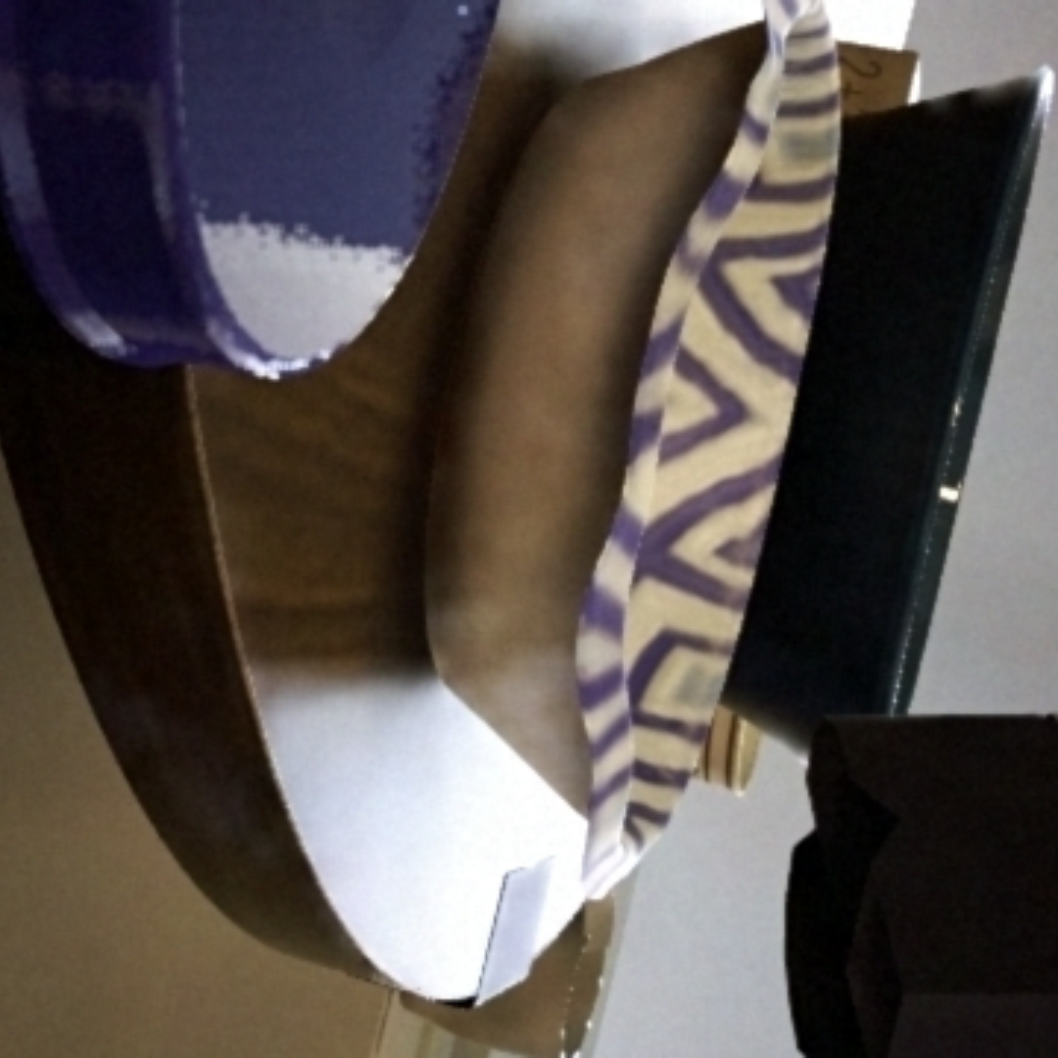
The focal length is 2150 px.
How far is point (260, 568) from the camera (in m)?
0.252
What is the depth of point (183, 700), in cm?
26.6
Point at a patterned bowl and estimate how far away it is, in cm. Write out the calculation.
Location: (568, 380)
Endpoints: (538, 778), (696, 41)
Size in the image = √((696 − 538)² + (778 − 41)²) = 754 px
Actual size ≈ 11.0 cm
Distance from the camera = focal length × actual size / size in the image = 2150 × 11.0 / 754 = 31.4 cm
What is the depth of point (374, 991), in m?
1.177
